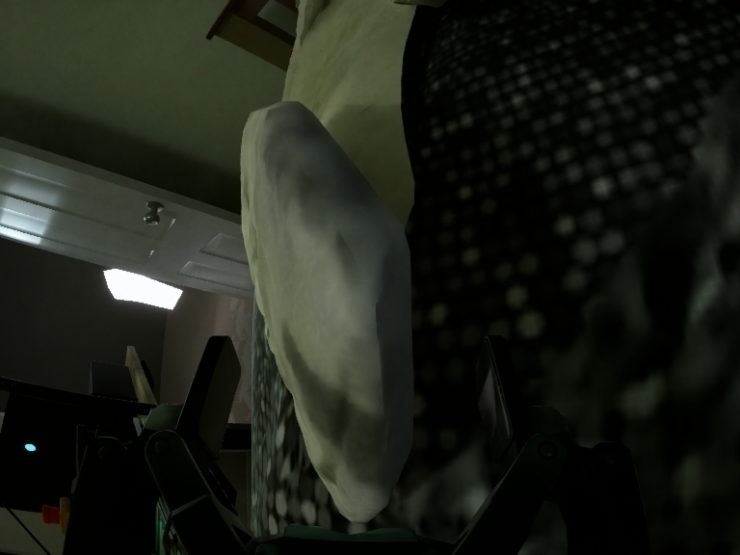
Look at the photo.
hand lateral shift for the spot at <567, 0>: right: 158 millimetres
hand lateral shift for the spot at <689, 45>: right: 199 millimetres
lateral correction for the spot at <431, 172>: right
